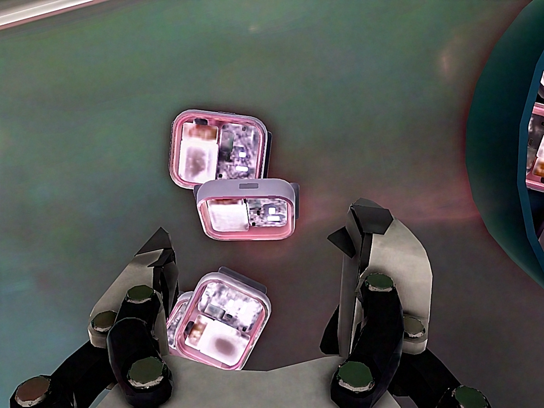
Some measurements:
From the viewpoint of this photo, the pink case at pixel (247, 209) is 8.6 in away.
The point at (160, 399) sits 3.5 in from the camera.
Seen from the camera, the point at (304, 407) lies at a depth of 3.6 in.
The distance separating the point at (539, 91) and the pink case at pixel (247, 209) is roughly 5.8 in.
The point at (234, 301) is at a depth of 8.7 in.
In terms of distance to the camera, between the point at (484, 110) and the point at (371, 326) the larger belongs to the point at (484, 110).
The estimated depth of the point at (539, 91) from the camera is 8.3 in.
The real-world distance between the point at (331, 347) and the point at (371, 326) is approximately 2.7 in.
